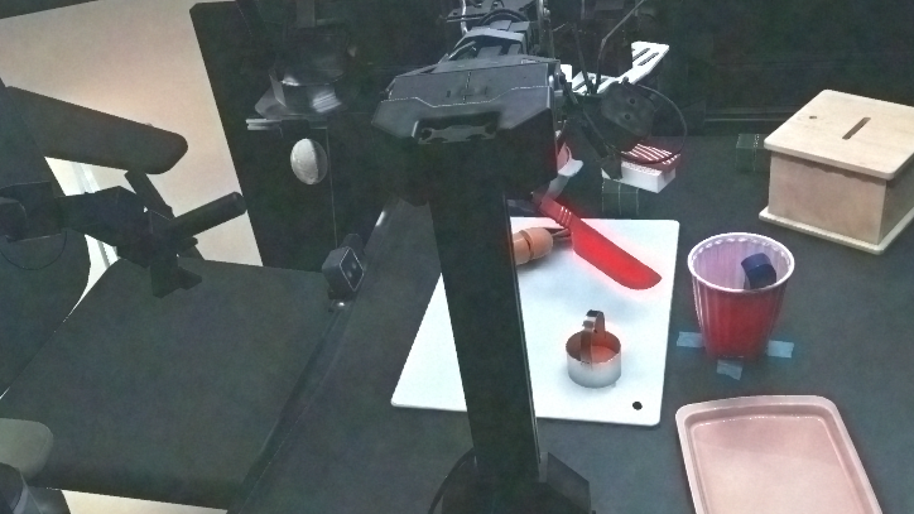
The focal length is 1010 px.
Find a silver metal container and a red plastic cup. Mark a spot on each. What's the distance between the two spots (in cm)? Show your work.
Silver metal container: at (606, 370), depth ≈ 102.0 cm
Red plastic cup: at (730, 322), depth ≈ 99.1 cm
Difference across the image ≈ 12.6 cm
Depth difference = 102.0 − 99.1 = 2.9 cm
Total distance = √(difference across the image² + depth difference²) = √(12.6² + 2.9²) = 12.9 cm
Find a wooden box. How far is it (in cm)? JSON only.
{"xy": [851, 201], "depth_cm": 113.2}
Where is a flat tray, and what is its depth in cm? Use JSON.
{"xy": [819, 496], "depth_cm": 88.2}
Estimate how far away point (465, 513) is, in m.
0.684
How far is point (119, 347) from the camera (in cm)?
152.1
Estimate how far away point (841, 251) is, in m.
1.154
